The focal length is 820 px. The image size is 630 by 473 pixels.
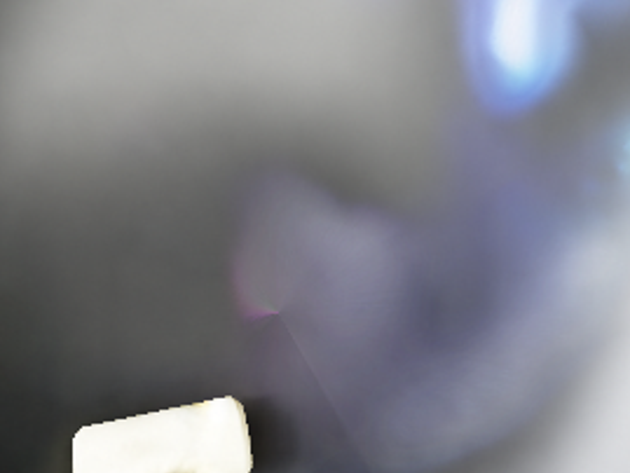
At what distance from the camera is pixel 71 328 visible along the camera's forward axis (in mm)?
205

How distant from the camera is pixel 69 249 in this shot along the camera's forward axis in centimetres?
20.5

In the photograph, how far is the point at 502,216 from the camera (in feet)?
0.691

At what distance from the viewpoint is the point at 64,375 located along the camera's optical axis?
204mm

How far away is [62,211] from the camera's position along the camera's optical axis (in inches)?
8.03

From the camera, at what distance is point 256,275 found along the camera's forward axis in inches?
8.38

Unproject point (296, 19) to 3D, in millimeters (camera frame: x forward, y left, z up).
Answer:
(205, 5, 54)

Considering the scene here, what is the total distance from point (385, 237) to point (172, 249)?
5.5cm

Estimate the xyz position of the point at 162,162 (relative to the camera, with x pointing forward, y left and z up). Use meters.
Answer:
(0.208, 0.039, 0.019)

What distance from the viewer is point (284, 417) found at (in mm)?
212

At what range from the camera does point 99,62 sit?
200mm

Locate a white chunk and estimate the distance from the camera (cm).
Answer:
(223, 455), 19.0 cm

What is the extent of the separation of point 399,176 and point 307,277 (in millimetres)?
35
